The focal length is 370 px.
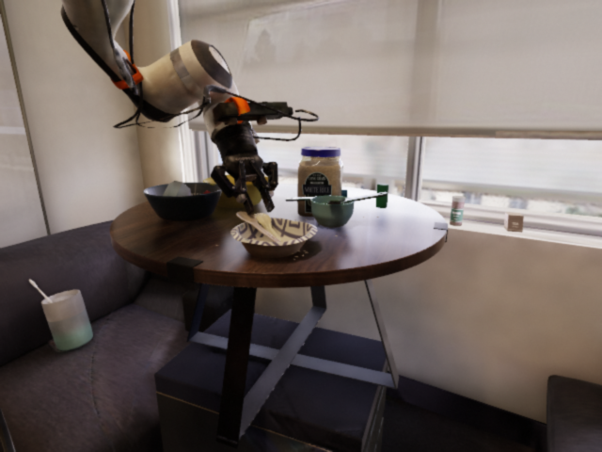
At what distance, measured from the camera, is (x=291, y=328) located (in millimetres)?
1200

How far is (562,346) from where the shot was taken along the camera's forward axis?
137.5 cm

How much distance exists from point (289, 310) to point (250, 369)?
99.9 cm

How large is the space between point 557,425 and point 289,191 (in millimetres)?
1113

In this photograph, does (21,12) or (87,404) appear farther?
(21,12)

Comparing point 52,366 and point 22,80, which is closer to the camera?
point 52,366

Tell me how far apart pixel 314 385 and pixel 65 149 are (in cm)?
176.5

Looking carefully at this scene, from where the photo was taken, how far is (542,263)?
1.340 meters

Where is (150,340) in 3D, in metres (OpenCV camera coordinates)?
(-0.618, 0.468, 1.527)

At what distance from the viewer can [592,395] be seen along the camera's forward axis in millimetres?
1239

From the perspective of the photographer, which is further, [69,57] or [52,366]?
[69,57]

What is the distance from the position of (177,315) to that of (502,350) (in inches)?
54.02

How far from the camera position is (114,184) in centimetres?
217.2

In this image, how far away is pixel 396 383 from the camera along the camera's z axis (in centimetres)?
94.0

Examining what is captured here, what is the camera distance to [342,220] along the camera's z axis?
77.0cm

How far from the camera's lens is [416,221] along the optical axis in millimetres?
841

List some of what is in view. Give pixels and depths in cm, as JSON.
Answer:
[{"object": "teal container", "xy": [324, 214], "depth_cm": 76.2}, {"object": "dark bowl", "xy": [192, 203], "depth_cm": 79.1}, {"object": "blue lid", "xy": [324, 151], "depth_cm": 82.6}, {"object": "clear container", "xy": [308, 185], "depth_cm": 84.7}]

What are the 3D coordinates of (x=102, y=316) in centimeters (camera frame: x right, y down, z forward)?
(-90.6, 41.6, 170.7)
